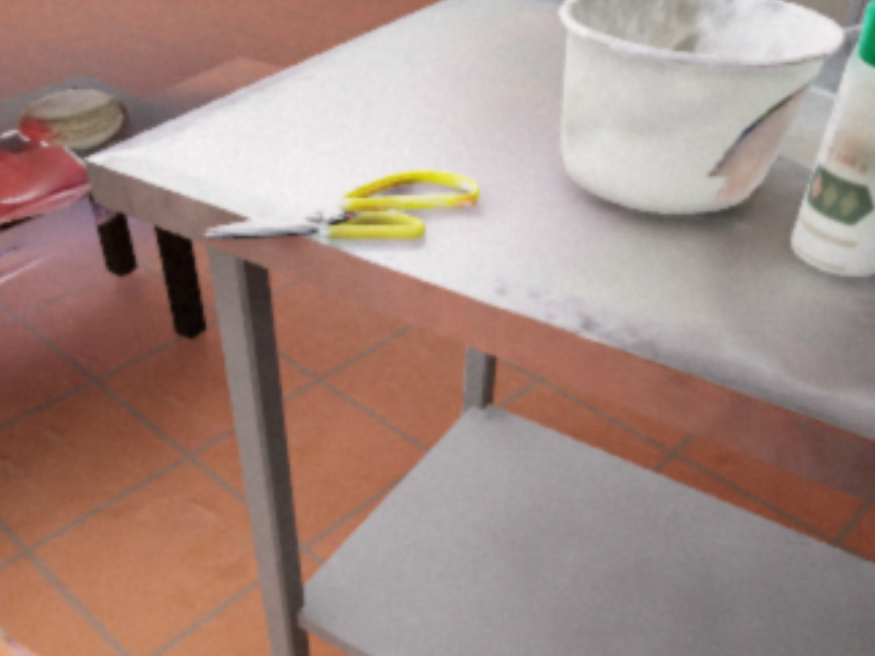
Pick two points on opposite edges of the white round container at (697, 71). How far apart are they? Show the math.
Actual size ≈ 15.3 cm
Opposite edges: (563, 98), (804, 98)
Apparent size = 804 - 563 = 241 px
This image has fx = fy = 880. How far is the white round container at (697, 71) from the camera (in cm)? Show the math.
Depth = focal length · actual size / apparent size = 880 · 15.3 / 241 = 55.9 cm
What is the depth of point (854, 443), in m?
0.435
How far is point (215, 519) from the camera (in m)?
1.405
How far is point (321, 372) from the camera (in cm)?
169.9
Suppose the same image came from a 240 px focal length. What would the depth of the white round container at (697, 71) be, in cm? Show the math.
Depth = focal length · actual size / apparent size = 240 · 15.3 / 241 = 15.2 cm
